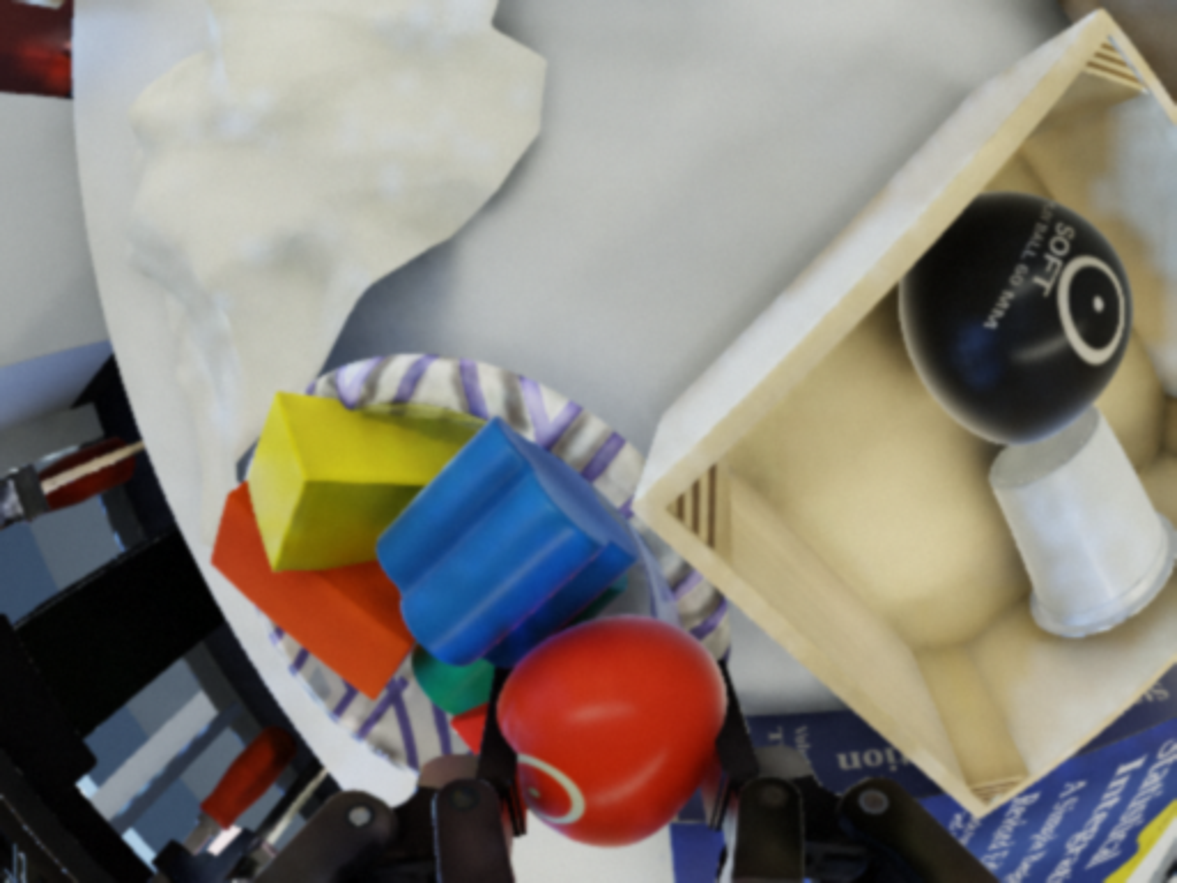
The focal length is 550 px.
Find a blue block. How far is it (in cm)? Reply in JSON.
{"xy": [525, 557], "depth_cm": 9.5}
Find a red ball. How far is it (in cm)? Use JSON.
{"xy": [619, 704], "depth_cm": 9.1}
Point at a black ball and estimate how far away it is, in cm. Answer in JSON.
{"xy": [985, 304], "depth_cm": 7.6}
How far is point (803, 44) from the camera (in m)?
0.110
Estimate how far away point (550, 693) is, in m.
0.095
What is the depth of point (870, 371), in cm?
12.9
